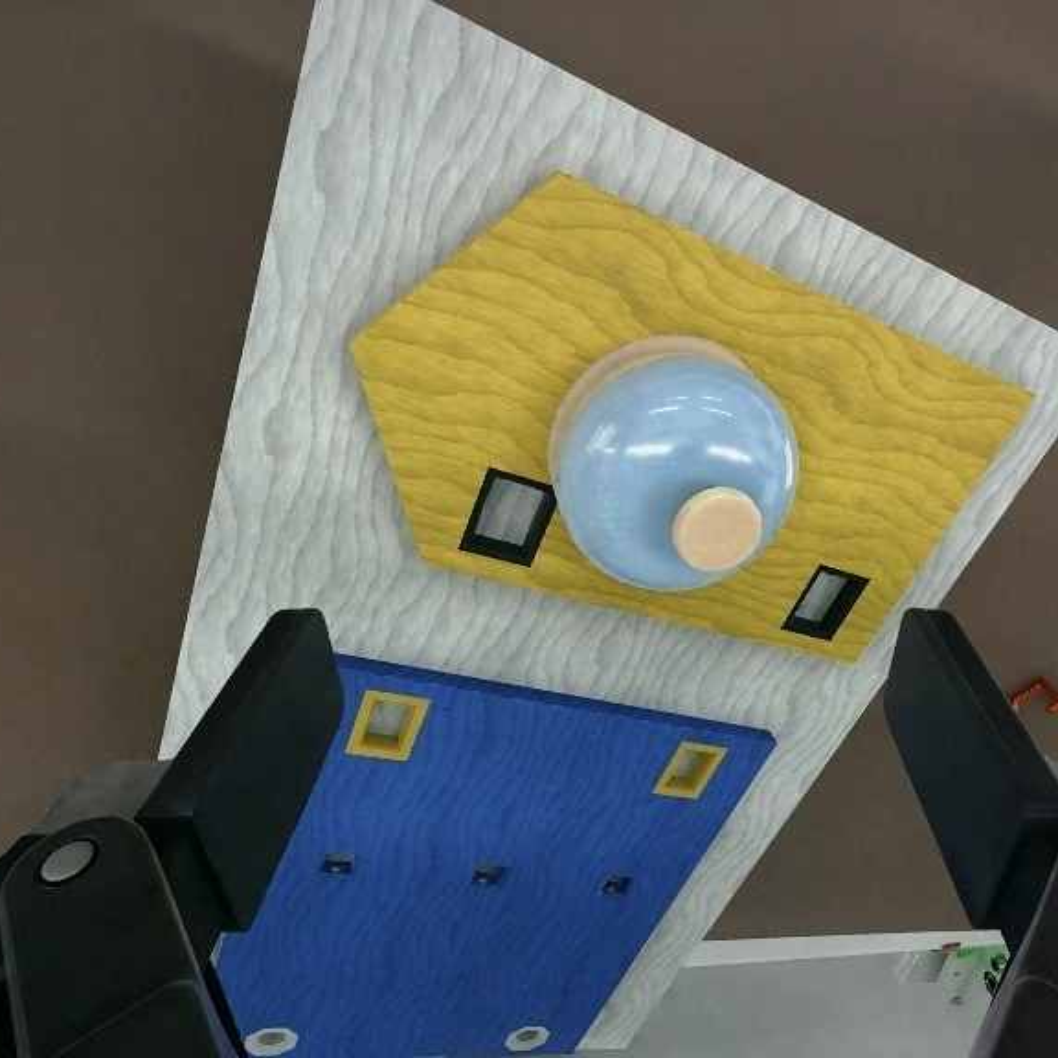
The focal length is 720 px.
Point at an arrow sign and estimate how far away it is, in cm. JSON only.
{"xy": [491, 344], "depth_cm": 17.0}
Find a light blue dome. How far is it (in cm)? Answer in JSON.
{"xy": [675, 498], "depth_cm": 16.1}
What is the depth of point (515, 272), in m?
0.16
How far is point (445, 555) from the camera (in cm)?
19.5
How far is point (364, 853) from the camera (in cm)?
24.5
